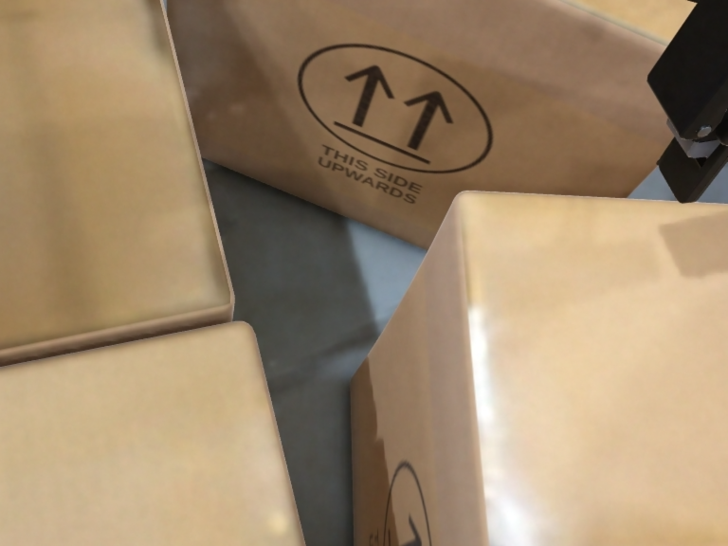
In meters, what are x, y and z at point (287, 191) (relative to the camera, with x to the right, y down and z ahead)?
(-0.065, -0.069, 0.732)

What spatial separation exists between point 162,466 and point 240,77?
0.356m

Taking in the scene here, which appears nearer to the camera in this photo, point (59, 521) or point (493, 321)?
point (59, 521)

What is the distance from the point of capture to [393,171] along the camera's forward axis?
25.50 inches

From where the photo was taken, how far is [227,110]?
0.655m

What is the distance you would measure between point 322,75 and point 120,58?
208mm

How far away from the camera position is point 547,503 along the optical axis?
1.108 feet

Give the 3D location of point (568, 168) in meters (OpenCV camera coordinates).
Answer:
(0.136, -0.070, 0.572)

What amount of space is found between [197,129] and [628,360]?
1.429ft

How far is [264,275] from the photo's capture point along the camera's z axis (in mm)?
705

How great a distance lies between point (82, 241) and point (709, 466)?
0.276 meters

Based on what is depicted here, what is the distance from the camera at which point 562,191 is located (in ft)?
1.956

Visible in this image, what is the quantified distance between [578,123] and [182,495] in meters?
0.337

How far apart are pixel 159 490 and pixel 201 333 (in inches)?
2.54

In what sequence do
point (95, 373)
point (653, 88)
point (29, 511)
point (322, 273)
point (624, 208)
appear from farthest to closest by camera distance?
point (322, 273)
point (624, 208)
point (95, 373)
point (29, 511)
point (653, 88)

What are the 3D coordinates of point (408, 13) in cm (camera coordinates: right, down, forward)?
(2.6, -15.1, 50.1)

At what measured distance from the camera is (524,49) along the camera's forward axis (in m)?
0.493

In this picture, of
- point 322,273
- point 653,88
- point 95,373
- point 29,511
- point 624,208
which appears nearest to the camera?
point 653,88

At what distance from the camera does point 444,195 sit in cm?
65.3

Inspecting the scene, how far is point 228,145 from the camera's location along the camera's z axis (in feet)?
2.293

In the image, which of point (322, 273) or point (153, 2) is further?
point (322, 273)

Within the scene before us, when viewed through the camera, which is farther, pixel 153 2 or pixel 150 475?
pixel 153 2

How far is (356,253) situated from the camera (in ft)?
2.389
